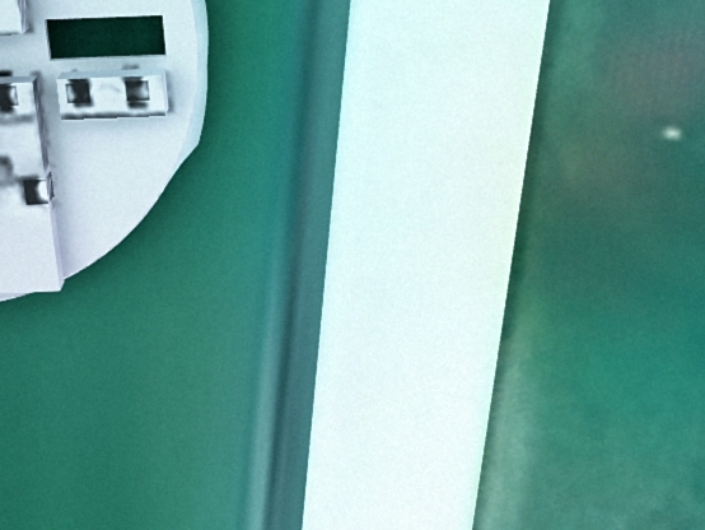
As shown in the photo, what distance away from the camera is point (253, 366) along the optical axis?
275 millimetres

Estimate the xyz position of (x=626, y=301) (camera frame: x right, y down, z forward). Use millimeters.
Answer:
(58, 8, 264)

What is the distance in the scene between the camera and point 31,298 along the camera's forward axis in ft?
0.88

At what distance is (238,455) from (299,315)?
38mm

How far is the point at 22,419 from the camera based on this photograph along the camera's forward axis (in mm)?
279

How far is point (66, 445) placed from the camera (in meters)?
0.28

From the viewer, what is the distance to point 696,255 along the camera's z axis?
260 mm

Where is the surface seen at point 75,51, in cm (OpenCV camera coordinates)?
(-5.5, -4.2, 24.5)

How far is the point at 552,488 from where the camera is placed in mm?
283

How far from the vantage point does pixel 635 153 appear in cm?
25.1

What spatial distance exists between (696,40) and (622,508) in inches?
4.29

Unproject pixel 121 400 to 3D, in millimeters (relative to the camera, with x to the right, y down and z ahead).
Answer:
(-51, 30, 278)

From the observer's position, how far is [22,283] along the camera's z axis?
244mm

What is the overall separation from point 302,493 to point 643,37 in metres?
0.13

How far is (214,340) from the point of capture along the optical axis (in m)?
0.27
